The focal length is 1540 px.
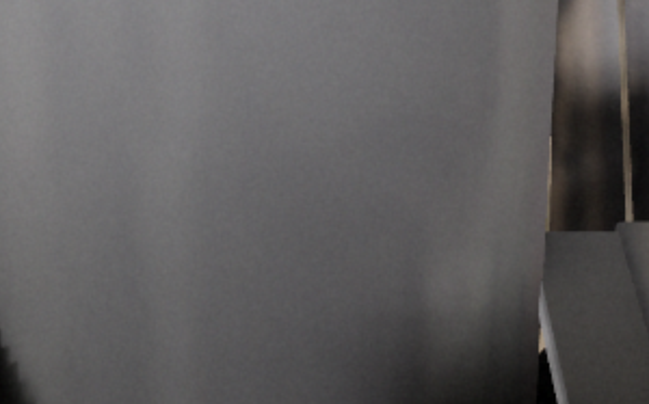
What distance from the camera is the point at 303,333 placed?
0.424ft

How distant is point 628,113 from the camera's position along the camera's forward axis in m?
0.235

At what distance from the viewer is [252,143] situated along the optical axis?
0.408 feet

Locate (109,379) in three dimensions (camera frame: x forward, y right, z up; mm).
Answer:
(130, -18, -15)

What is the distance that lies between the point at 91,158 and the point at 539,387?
0.046 m

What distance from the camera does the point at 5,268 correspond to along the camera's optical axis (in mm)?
127

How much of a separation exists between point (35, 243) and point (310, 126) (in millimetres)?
25

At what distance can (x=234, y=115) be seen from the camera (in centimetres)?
12.3

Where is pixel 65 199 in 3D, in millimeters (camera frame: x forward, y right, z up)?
(125, -21, 0)

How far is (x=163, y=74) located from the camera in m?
0.122

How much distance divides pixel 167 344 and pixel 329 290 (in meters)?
0.014

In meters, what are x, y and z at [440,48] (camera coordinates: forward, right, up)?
(0.122, 0.009, 0.012)

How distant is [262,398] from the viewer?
0.131 m

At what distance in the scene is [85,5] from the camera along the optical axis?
0.120 m

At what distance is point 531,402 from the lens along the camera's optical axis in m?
0.132
